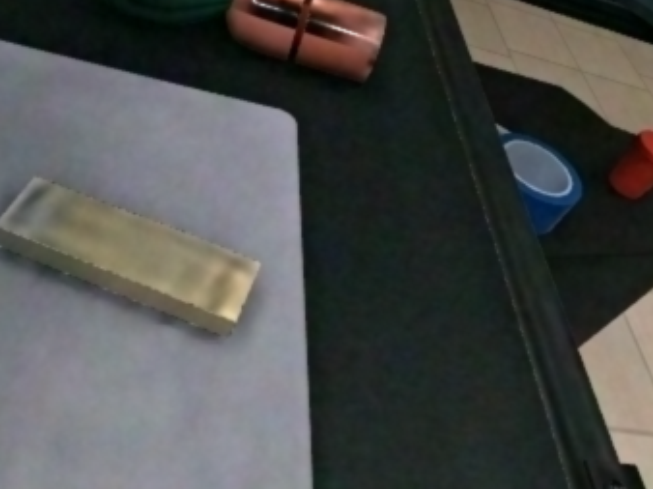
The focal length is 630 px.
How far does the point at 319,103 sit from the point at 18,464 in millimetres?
216

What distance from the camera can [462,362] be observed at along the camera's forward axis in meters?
0.239

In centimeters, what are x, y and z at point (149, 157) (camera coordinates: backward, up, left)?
(-23.9, 3.4, 6.8)

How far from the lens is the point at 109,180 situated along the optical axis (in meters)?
0.225

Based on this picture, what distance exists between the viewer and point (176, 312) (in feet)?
0.640

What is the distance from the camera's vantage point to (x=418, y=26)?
15.97 inches

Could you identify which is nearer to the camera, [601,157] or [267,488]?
[267,488]

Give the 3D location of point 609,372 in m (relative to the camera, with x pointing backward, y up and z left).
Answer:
(-1.392, -0.277, -0.611)

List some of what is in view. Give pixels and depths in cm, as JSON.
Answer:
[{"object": "pale yellow block", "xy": [122, 248], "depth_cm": 19.5}, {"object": "orange toy carrot", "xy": [271, 29], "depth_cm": 30.2}]

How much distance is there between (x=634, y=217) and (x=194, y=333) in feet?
2.210

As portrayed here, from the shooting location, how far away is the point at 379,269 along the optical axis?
25.5 cm

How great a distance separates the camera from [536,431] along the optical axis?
230 millimetres

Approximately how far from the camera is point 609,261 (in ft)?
2.271

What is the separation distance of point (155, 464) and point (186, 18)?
0.216 meters

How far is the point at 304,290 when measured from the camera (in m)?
0.234

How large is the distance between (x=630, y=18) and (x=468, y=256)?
1.129ft
